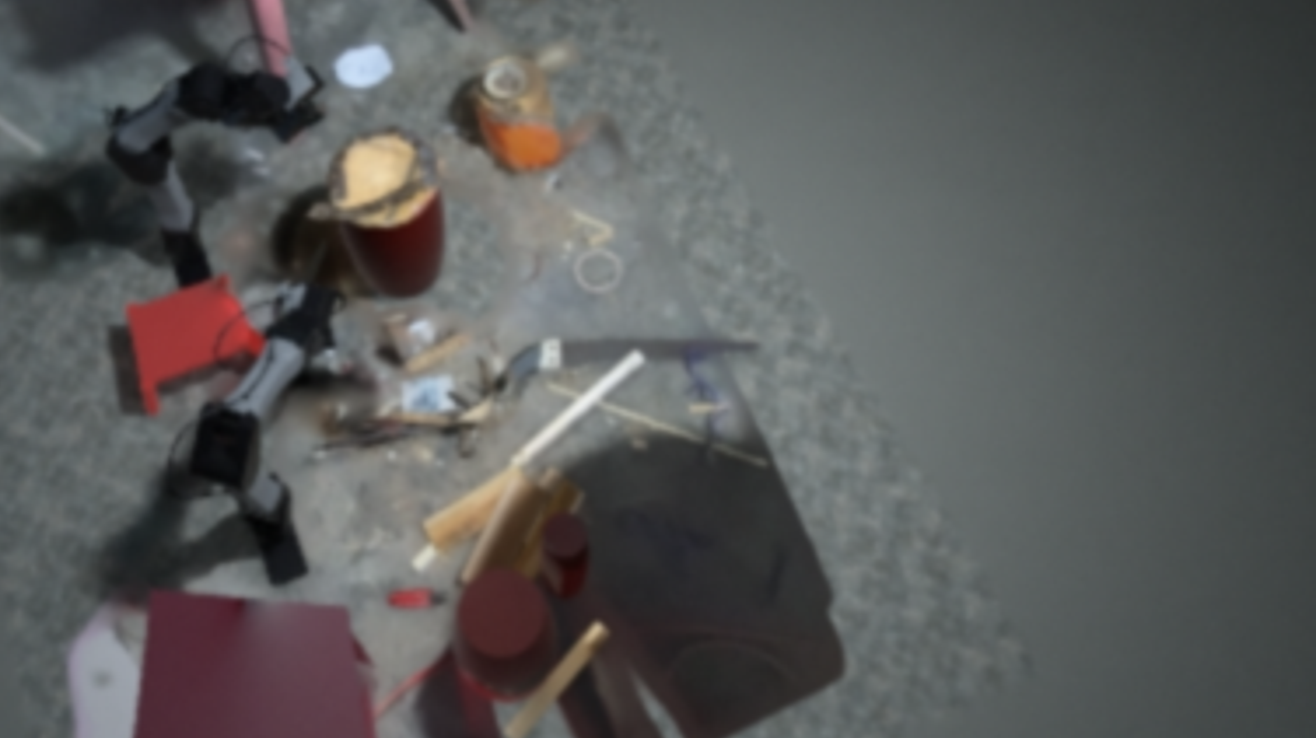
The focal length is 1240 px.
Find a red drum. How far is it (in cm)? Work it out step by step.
Position in the image: (491, 634)
Opposite edges: (452, 636), (556, 636)
Size in pixels = 556 − 452 = 104 px
True size ≈ 15.9 cm
Distance from the camera = focal length × true size ÷ size in pixels = 1240 × 15.9 ÷ 104 = 189.6 cm
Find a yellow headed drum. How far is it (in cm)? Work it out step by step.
Position in the image: (400, 267)
Opposite edges: (341, 230), (440, 197)
Size in pixels = √((440 − 341)² + (230 − 197)²) = 104 px
True size ≈ 19.1 cm
Distance from the camera = focal length × true size ÷ size in pixels = 1240 × 19.1 ÷ 104 = 227.7 cm
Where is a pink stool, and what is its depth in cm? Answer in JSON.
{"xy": [246, 711], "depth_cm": 179.4}
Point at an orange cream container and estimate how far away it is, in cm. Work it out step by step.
Position in the image: (526, 120)
Opposite edges: (498, 59), (535, 170)
Size in pixels = √((535 − 498)² + (170 − 59)²) = 117 px
True size ≈ 24.4 cm
Distance from the camera = focal length × true size ÷ size in pixels = 1240 × 24.4 ÷ 117 = 258.6 cm
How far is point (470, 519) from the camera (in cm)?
221.8
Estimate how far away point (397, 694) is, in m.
2.080
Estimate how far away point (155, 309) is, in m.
2.363
